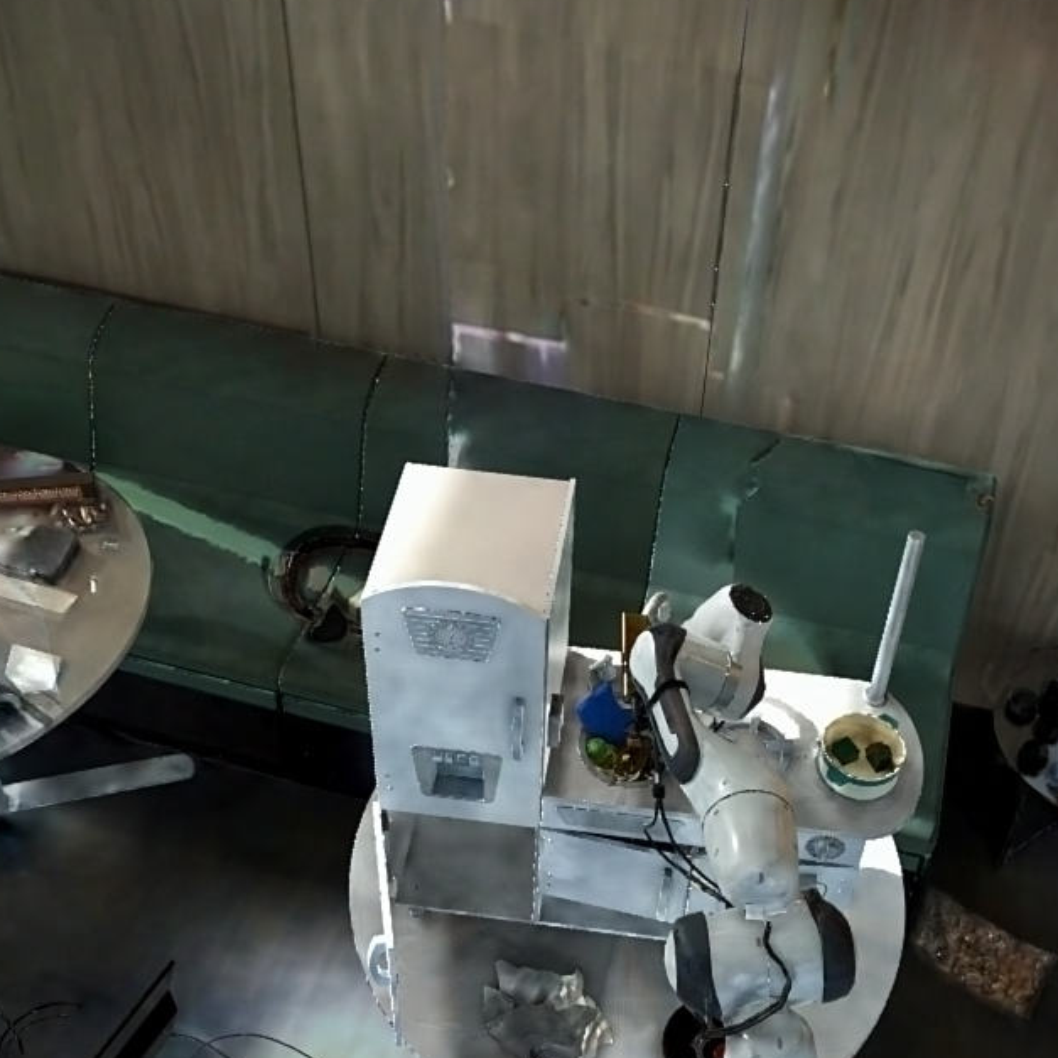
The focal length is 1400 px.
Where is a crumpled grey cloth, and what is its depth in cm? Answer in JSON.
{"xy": [537, 996], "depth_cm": 229.2}
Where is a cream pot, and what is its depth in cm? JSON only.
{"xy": [866, 733], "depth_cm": 217.2}
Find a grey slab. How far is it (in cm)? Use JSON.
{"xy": [22, 557], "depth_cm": 302.6}
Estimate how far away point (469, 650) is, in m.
1.914
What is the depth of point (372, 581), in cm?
191.3
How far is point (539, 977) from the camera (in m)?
2.313
